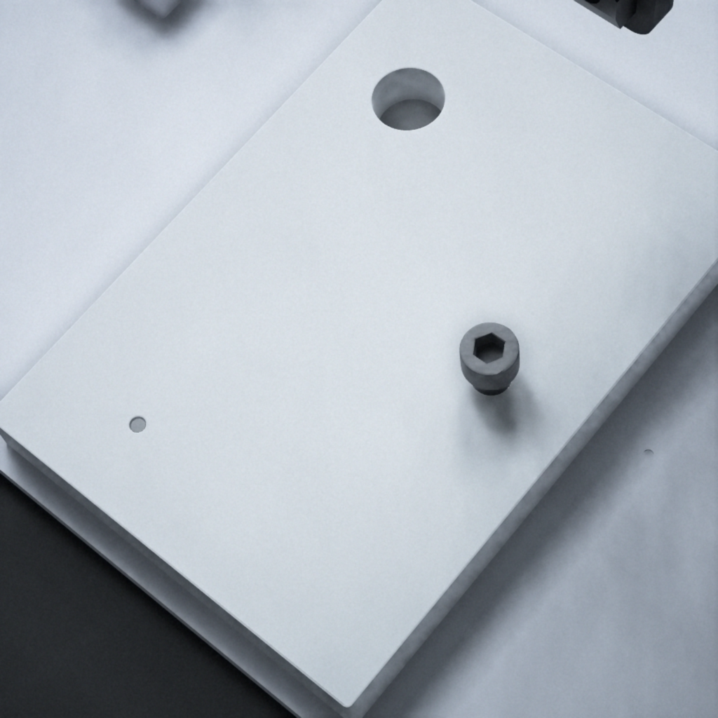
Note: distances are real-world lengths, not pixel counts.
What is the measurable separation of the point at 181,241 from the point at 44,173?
0.049m

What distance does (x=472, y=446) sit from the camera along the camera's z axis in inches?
14.25

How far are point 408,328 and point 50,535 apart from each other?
9.2 centimetres

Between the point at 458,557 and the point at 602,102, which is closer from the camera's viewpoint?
the point at 458,557

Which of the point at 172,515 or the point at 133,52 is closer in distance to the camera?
the point at 172,515

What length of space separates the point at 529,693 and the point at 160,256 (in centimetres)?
12.6

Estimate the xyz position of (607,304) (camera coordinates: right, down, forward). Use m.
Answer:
(0.054, -0.012, 0.373)

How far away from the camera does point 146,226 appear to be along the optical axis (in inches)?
16.09

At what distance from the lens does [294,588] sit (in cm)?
35.3

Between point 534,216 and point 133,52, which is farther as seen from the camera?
point 133,52

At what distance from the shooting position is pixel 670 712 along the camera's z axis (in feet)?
1.145

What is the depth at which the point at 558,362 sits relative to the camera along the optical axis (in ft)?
1.208

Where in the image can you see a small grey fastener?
(488, 371)

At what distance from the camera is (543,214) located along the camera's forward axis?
0.384 m

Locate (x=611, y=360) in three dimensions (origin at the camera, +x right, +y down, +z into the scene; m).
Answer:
(0.054, 0.000, 0.367)

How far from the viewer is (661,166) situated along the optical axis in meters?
0.386

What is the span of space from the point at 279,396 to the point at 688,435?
0.089 metres

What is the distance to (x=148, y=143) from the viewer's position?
0.419 meters
